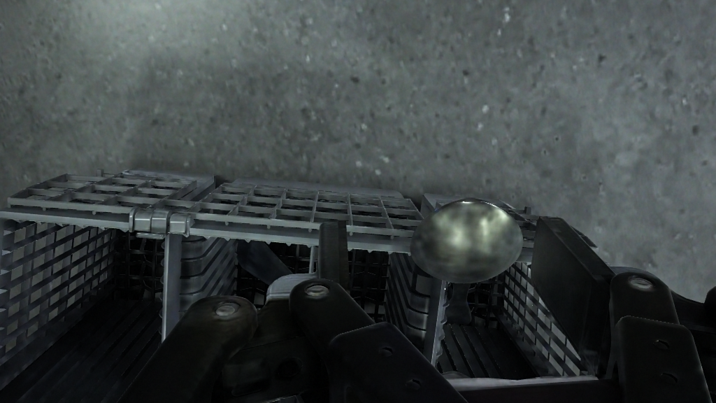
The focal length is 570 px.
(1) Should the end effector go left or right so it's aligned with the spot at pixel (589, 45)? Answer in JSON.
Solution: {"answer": "right"}
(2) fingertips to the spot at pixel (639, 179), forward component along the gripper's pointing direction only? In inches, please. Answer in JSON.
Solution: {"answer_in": 5.4}
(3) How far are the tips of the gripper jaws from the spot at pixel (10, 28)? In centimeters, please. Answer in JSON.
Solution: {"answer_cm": 25.3}
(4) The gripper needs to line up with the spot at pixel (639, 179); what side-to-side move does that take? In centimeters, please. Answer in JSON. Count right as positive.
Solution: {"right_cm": 13.9}
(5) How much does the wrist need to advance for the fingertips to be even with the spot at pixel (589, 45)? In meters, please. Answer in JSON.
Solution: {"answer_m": 0.150}
